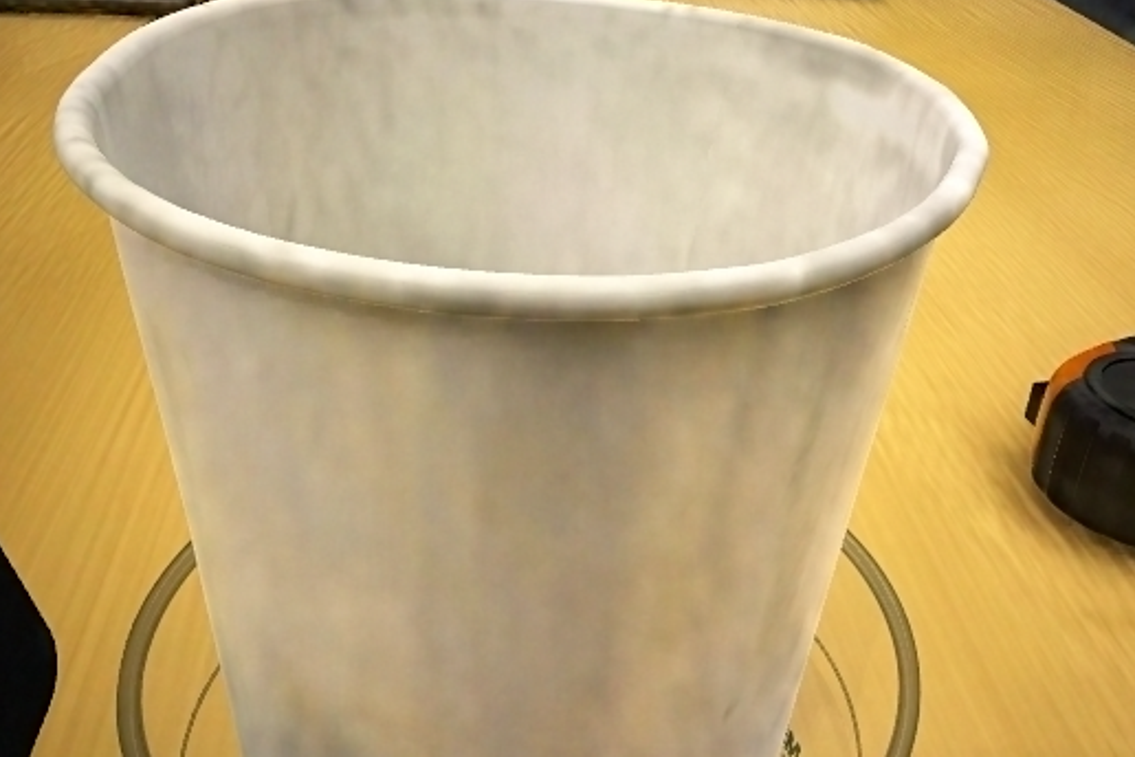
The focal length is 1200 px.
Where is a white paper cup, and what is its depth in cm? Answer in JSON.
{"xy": [548, 483], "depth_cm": 8.4}
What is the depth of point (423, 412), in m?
0.081
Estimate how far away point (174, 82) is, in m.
0.118
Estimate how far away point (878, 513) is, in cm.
35.1
